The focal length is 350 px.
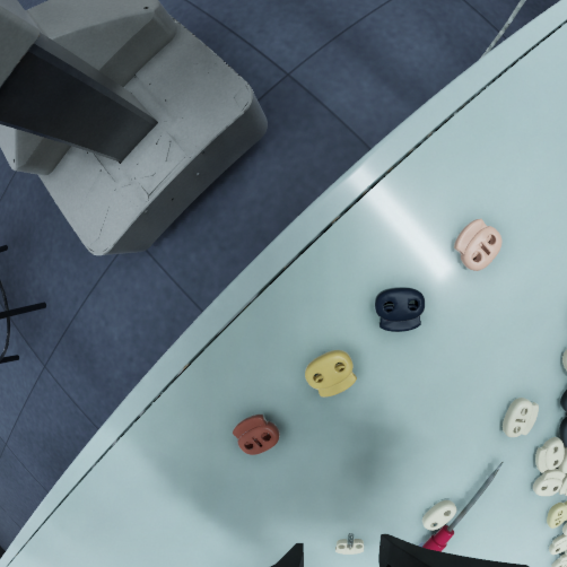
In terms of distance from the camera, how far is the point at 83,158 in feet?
2.27

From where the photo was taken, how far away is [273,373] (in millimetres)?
141

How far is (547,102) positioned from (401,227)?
9.7 cm

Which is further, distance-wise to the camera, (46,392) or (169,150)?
(46,392)

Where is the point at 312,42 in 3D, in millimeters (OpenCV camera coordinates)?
(70, -693, 839)

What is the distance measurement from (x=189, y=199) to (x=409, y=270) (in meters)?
0.78

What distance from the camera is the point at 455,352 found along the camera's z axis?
0.429 ft

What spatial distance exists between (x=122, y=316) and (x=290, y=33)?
0.98m

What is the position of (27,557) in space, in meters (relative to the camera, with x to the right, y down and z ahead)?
(-0.253, 0.251, 0.196)

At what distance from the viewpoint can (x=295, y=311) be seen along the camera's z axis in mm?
137

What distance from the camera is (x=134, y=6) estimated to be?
0.51 metres

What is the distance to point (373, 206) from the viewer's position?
129 millimetres

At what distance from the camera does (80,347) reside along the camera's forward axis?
1034mm

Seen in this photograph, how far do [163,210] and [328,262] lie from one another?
0.72 metres

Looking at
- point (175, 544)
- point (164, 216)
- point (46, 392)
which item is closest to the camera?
point (175, 544)

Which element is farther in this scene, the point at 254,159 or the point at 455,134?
the point at 254,159

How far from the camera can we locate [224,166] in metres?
0.81

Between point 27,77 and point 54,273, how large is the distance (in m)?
0.85

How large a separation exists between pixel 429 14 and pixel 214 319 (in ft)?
3.78

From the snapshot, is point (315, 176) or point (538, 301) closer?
point (538, 301)

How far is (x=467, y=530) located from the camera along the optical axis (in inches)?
5.50

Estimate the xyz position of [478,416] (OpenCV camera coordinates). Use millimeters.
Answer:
(87, 59, 132)

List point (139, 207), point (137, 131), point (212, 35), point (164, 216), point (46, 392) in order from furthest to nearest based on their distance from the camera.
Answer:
point (46, 392)
point (212, 35)
point (164, 216)
point (139, 207)
point (137, 131)
